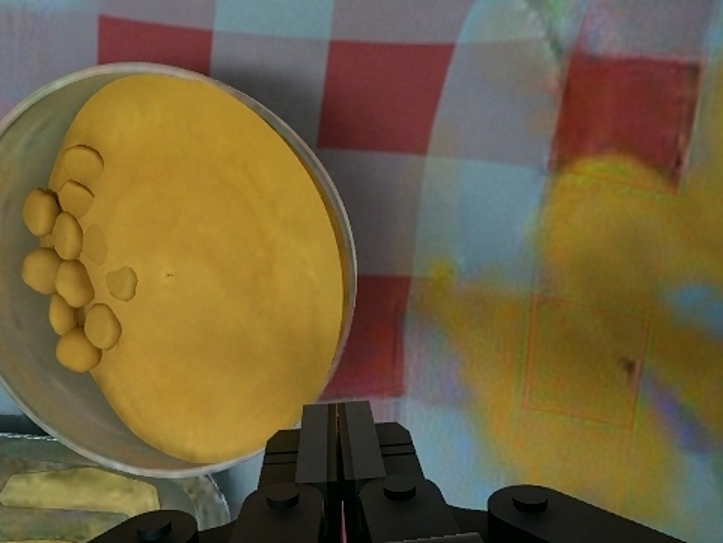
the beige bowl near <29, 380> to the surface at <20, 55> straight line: 112 mm
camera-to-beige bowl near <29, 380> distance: 229 mm
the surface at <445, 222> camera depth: 252 mm
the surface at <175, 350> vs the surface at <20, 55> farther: the surface at <20, 55>
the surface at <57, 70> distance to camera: 257 mm
